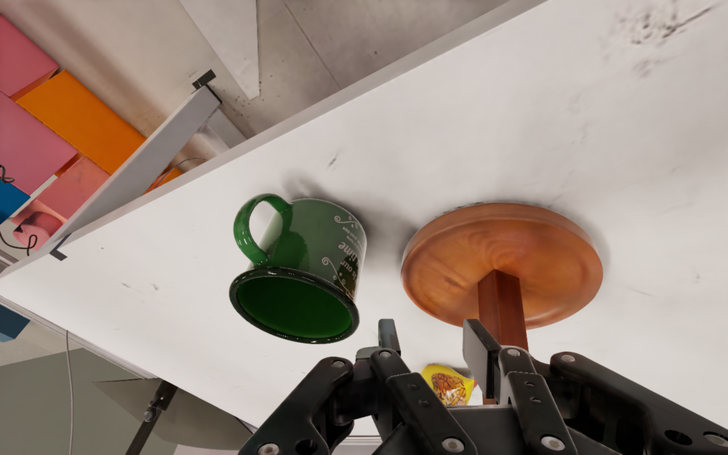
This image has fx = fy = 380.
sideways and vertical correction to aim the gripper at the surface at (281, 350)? 137 mm left, 149 mm down
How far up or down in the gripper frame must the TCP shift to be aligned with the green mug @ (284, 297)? 16 mm down
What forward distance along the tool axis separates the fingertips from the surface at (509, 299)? 75 mm
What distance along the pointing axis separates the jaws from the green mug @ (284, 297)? 111 mm
